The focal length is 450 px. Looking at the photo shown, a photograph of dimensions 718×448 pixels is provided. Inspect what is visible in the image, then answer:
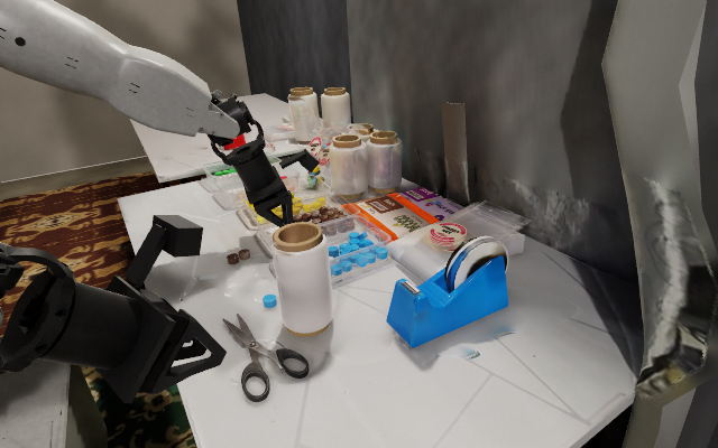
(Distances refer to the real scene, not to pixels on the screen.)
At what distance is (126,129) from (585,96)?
7.839 ft

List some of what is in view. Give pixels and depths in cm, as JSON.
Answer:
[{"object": "blue tape dispenser", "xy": [466, 300], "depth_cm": 57.1}, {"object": "black handled scissors", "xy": [279, 355], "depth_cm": 54.5}, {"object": "stretch film roll", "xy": [387, 142], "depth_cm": 94.6}]

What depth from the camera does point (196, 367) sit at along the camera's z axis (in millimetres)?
403

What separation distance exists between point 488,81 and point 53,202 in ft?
6.40

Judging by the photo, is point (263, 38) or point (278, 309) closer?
point (278, 309)

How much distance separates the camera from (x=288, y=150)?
124.5cm

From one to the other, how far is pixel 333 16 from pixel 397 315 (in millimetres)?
1265

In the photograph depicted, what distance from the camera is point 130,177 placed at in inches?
86.41

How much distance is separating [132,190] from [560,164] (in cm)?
187.7

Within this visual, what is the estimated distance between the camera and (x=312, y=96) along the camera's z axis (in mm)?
1227

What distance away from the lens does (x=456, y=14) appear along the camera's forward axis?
31.48 inches

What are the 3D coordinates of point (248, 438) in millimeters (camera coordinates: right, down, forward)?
(-111, 215, 452)

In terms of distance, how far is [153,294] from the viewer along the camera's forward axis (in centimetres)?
40.3

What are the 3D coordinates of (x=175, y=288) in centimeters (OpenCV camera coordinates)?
(-28.5, 10.0, 70.3)

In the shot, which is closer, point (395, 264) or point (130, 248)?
point (395, 264)

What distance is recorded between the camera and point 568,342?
55.1 cm

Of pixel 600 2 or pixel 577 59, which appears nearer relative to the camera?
pixel 600 2

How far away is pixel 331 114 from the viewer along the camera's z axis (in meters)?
1.26
